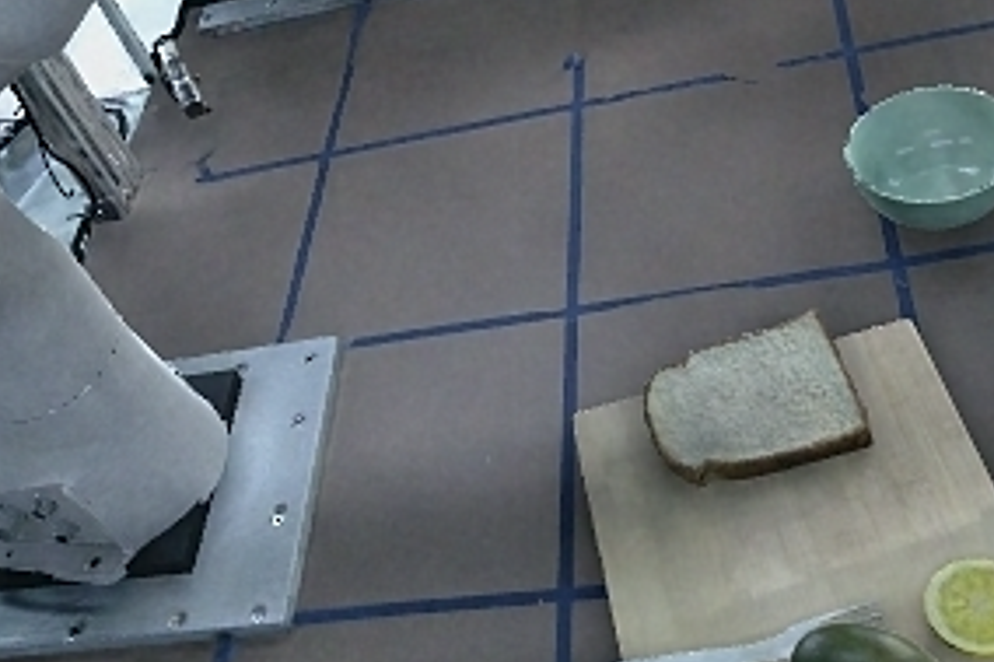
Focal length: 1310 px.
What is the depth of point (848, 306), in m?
0.926
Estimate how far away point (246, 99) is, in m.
1.366
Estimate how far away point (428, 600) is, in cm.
86.6
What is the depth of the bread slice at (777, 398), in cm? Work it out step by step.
Physical span: about 13.4 cm
Edge pixels: (651, 439), (849, 376)
Apparent span = sqrt((849 - 651)^2 + (439 - 376)^2) = 208 px
Distance from the camera = focal length * physical span / apparent span = 1310 * 13.4 / 208 = 84.4 cm
